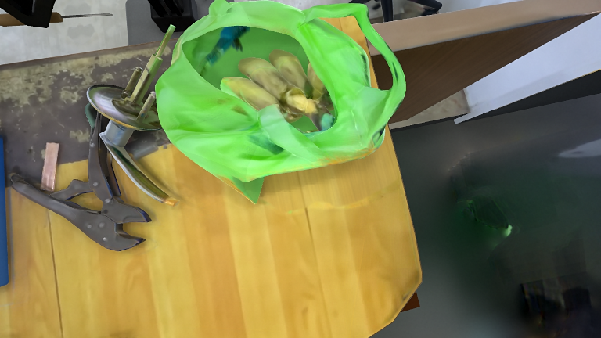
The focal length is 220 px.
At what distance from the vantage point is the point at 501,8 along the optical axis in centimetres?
38.8

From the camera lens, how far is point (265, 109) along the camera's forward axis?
23.5 centimetres

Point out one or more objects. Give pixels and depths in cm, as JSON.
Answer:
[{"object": "green plastic bag", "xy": [359, 111], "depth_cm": 23.4}, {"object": "chrome door handle", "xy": [106, 98], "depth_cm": 22.5}, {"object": "locking pliers", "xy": [110, 236], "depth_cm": 24.3}]

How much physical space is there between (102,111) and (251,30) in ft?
0.604

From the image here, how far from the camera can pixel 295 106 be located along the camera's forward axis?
244 millimetres

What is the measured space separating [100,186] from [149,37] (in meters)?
0.987

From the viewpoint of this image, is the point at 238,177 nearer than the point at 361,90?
Yes

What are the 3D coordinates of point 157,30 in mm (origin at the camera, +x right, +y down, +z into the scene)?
(-615, -598, 932)

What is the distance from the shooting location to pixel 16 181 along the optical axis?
24.3 cm

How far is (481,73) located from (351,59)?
598 millimetres

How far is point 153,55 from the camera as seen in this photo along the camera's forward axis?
0.699 ft

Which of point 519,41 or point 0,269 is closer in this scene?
point 0,269

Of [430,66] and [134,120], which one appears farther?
[430,66]

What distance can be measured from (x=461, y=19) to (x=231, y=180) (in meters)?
0.476

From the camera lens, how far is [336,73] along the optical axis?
0.237 meters

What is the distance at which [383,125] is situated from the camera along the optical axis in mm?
233

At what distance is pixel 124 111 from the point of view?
22.4 centimetres

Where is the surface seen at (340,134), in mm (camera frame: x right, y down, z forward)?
(42, -36, 228)
